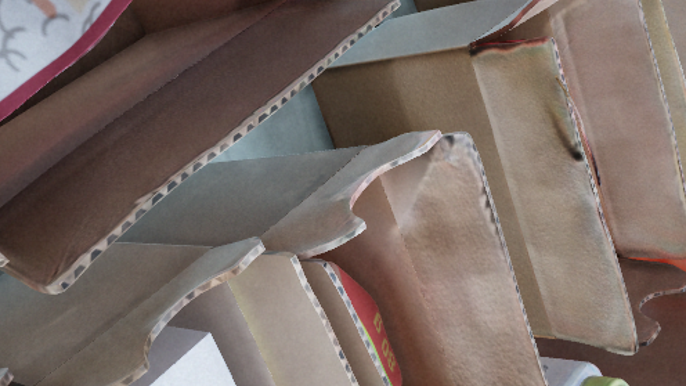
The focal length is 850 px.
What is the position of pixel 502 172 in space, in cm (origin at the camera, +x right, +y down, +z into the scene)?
(10.0, -1.3, 53.7)

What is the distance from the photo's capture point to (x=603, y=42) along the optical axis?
569mm

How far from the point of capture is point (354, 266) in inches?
19.65

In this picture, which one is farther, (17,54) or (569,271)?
(569,271)

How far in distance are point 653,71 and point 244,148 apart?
0.27 meters

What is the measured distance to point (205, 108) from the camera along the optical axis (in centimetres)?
33.1

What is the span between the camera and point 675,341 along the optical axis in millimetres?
705

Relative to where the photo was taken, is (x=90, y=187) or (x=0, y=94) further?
(x=0, y=94)

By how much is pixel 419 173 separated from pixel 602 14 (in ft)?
0.70

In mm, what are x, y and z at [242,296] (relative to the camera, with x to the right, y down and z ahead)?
(-44, 45, 370)

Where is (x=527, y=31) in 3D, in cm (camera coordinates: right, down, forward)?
(12.8, -11.2, 59.5)

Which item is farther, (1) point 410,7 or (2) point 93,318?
(1) point 410,7

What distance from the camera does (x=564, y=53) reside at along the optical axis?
1.923 feet

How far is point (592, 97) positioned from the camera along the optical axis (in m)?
0.59

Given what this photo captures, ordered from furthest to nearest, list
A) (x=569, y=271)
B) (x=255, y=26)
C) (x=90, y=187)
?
(x=569, y=271) > (x=255, y=26) > (x=90, y=187)

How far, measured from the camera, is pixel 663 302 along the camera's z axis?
74.6cm

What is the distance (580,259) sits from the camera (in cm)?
53.1

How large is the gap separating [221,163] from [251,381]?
164 millimetres

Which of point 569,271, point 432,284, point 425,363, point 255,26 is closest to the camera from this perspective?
point 255,26

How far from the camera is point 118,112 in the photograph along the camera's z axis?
1.132 feet

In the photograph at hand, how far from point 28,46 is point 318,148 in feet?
0.99

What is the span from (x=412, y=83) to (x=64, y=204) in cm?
30.0

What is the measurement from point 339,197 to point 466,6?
26.9cm
